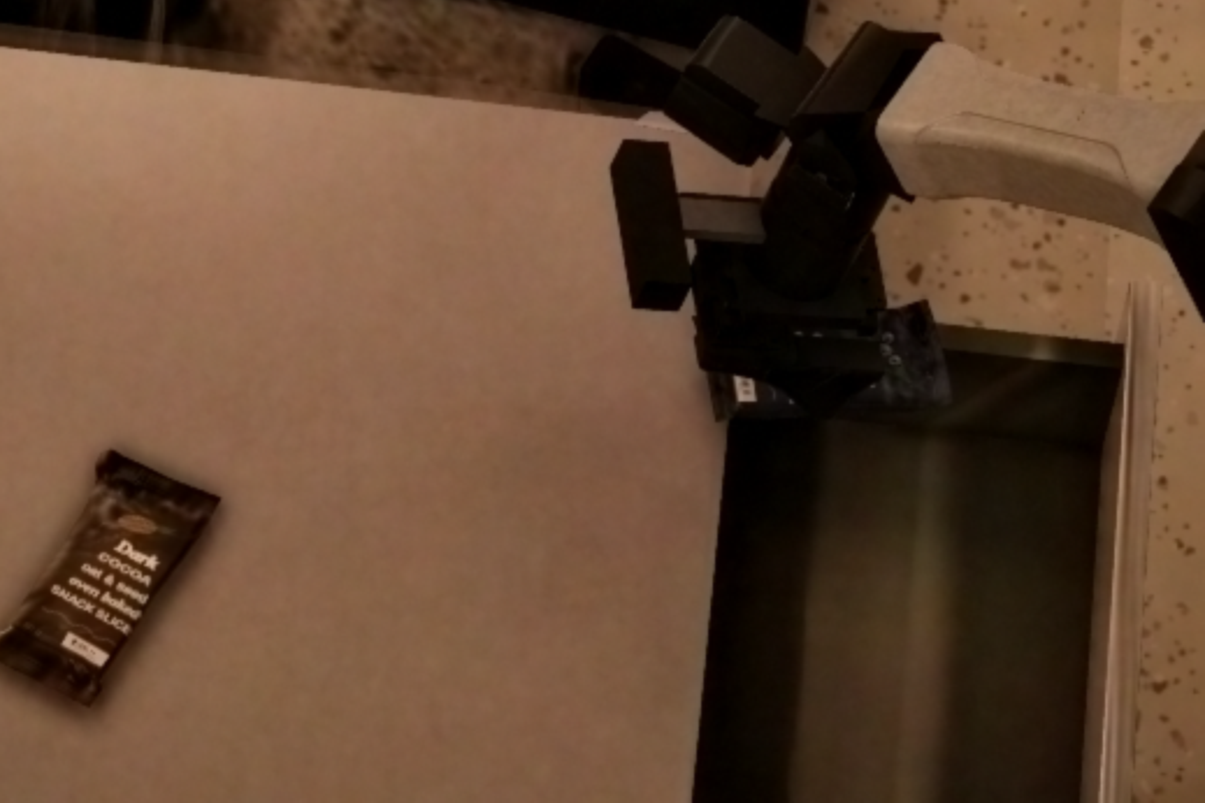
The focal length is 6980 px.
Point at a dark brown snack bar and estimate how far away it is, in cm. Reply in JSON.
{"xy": [42, 639], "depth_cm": 364.3}
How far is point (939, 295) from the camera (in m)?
4.748
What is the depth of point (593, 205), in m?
3.798
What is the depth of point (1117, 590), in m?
3.815
